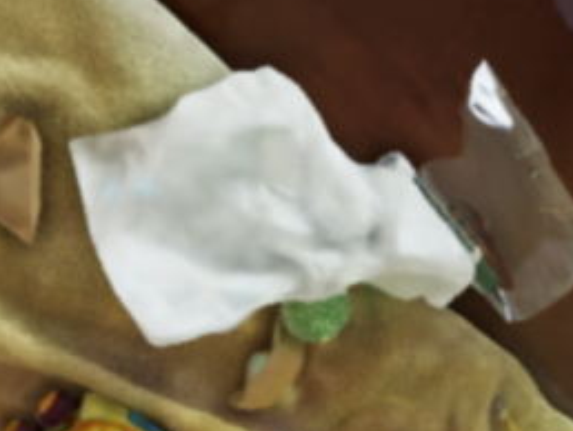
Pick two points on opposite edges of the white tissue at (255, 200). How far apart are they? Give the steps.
Actual span ≈ 15.9 cm
Edge pixels: (89, 223), (410, 179)
Span in pixels = √((410 − 89)² + (223 − 179)²) = 324 px
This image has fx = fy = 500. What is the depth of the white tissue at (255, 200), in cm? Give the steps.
Depth = focal length × actual span ÷ span in pixels = 500 × 15.9 ÷ 324 = 24.5 cm
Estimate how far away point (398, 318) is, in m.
0.30
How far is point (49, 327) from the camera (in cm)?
24.4
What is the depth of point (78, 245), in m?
0.24
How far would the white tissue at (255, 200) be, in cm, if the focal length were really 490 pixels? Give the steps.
Depth = focal length × actual span ÷ span in pixels = 490 × 15.9 ÷ 324 = 24.0 cm
